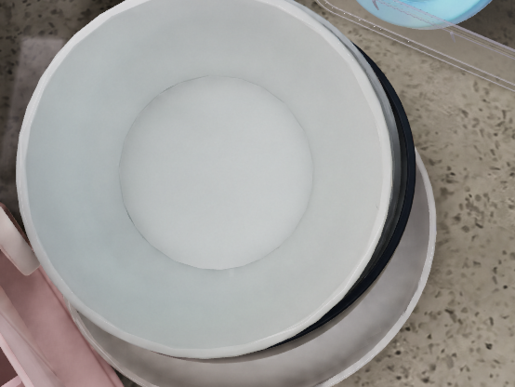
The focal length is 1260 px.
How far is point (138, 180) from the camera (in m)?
0.560
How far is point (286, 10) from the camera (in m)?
0.510
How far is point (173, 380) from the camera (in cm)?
56.8
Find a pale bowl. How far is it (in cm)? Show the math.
Position in the image: (178, 177)
Edge pixels: (16, 171), (392, 171)
Span in pixels = 392 - 16 = 376 px
Physical span ~ 15.1 cm
Distance from the camera = focal length * physical span / span in pixels = 1260 * 15.1 / 376 = 50.6 cm
